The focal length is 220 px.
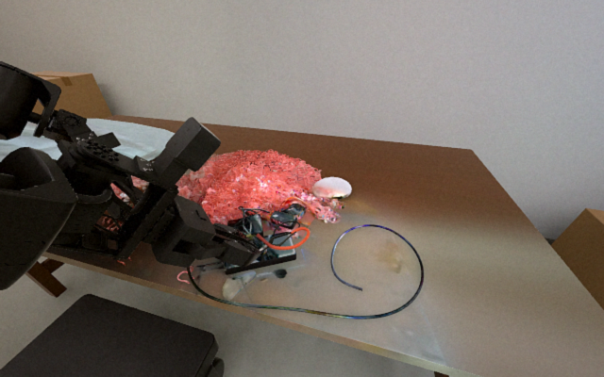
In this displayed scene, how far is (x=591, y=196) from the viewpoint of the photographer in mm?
1165

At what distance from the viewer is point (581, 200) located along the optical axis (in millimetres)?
1188

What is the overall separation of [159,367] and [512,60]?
1.794 meters

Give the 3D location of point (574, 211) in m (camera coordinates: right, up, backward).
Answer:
(1.493, -0.127, -1.229)

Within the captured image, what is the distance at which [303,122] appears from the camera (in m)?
1.524

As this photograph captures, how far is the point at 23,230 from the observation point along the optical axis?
0.449ft

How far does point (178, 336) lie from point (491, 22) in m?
1.731

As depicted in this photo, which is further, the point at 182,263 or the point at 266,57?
the point at 266,57

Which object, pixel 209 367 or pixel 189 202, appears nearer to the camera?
pixel 189 202

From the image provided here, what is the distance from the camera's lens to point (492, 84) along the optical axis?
1.069 m

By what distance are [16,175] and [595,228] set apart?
1.800 meters

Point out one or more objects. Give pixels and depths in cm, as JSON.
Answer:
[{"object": "translucent plastic scrap", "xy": [243, 279], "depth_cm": 47.0}]

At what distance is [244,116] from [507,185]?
1724 mm

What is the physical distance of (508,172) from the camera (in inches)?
48.98

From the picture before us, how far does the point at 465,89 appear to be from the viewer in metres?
1.114

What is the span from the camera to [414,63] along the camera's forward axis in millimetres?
1133

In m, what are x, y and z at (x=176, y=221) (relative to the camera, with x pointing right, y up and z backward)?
(-0.147, -0.039, -0.263)

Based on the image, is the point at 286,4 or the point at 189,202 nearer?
the point at 189,202
